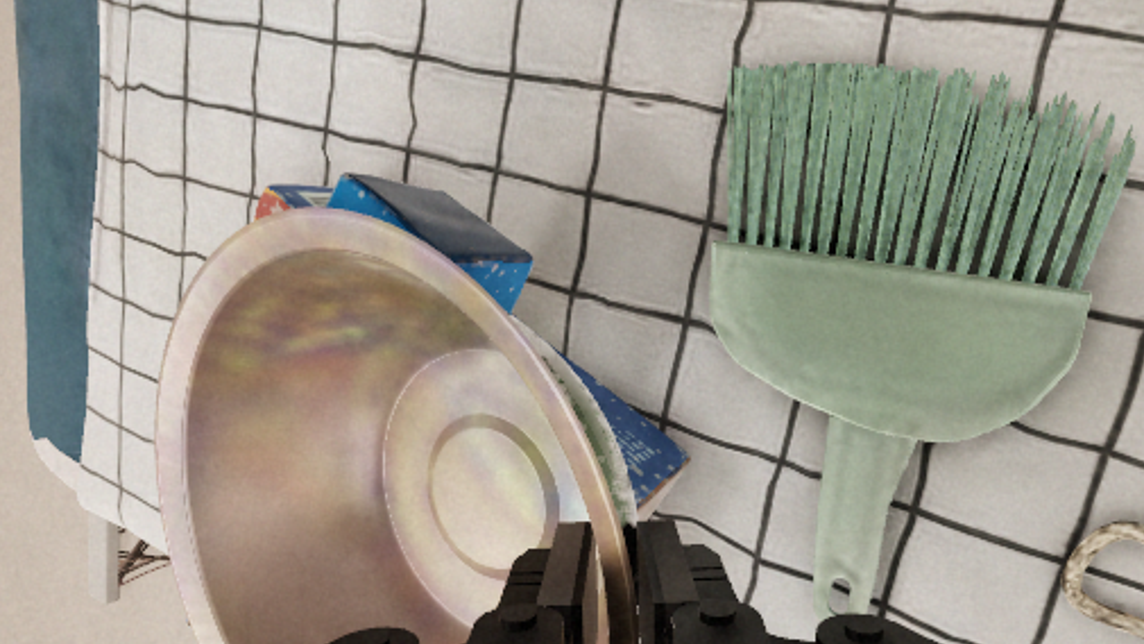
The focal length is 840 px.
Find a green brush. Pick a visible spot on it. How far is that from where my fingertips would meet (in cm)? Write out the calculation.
Where the fingertips would meet: at (618, 586), depth ≈ 15.1 cm
Green brush: at (900, 320), depth ≈ 26.5 cm
Forward = object depth - fingertip depth = 26.5 - 15.1 = 11.4 cm
Right of the fingertips ≈ 8.6 cm
Down from the fingertips ≈ -5.7 cm
Total distance = √(forward² + right² + down²) = √(11.4² + 8.6² + (-5.7)²) = 15.4 cm
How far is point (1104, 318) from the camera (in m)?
0.25
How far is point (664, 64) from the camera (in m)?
0.30
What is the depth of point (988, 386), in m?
0.26
